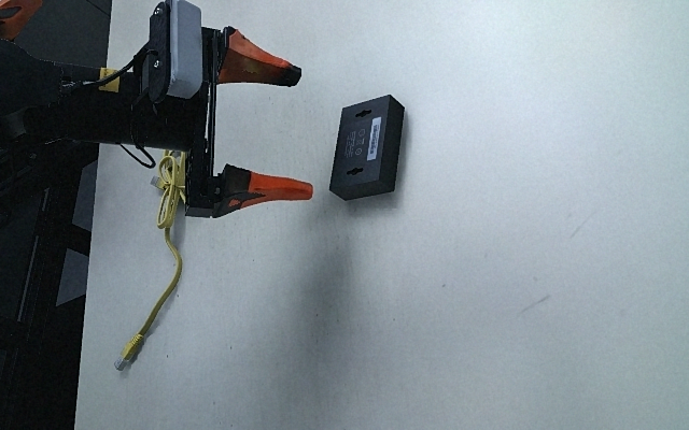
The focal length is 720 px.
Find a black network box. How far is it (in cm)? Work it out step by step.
Pixel: (369, 162)
Endpoints: (360, 197), (373, 99)
Apparent size = √((373 - 360)² + (197 - 99)²) = 99 px
Physical size ≈ 8.7 cm
Depth = focal length × physical size / apparent size = 720 × 8.7 / 99 = 63.3 cm
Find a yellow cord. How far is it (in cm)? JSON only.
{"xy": [125, 356], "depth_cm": 71.6}
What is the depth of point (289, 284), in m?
0.627
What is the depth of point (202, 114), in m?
0.546
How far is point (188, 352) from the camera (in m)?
0.673
